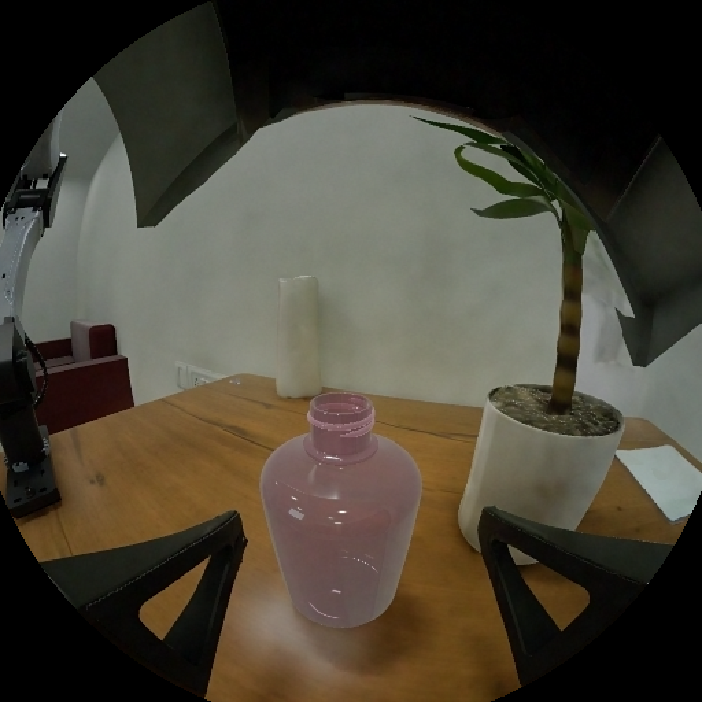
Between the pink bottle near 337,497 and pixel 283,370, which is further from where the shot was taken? Pixel 283,370
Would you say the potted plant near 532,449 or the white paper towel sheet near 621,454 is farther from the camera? The white paper towel sheet
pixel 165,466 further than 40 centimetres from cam No
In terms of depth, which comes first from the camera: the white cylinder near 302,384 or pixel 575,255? Pixel 575,255
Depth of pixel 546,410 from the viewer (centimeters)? 14 centimetres
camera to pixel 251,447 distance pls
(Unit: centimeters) 27 centimetres
